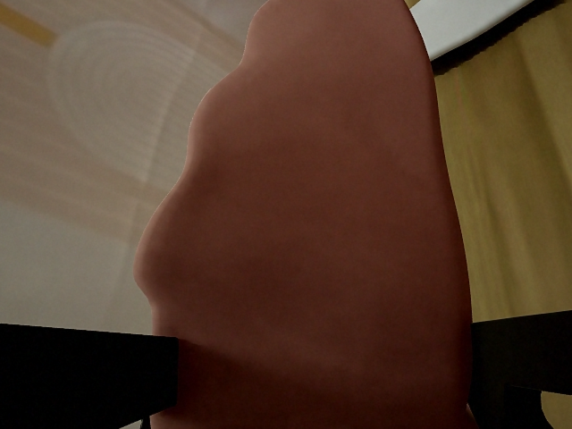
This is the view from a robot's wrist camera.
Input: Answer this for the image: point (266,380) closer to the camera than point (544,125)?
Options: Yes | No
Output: Yes
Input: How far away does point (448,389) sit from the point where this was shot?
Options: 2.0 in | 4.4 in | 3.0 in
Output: 3.0 in
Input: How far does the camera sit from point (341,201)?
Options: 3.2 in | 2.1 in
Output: 3.2 in
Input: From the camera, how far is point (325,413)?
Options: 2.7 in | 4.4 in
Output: 2.7 in
